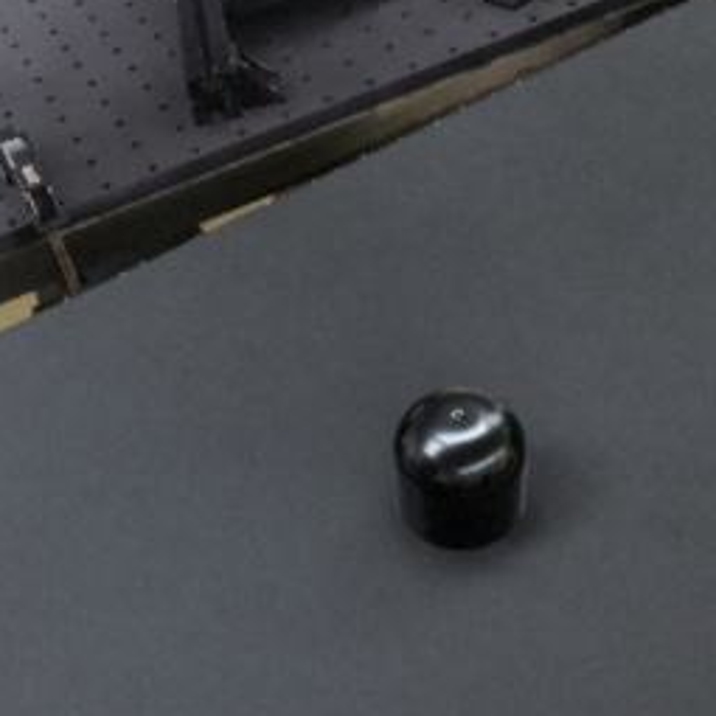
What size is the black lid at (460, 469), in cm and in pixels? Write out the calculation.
True size ≈ 6.5 cm
Opposite edges: (460, 388), (460, 550)
Size in pixels = 550 - 388 = 162 px
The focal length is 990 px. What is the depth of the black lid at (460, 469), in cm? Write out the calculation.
Depth = focal length * true size / size in pixels = 990 * 6.5 / 162 = 39.7 cm
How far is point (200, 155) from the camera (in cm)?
59.5
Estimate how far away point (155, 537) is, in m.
0.426
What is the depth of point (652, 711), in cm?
34.5
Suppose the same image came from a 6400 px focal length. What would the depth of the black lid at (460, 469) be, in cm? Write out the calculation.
Depth = focal length * true size / size in pixels = 6400 * 6.5 / 162 = 256.8 cm
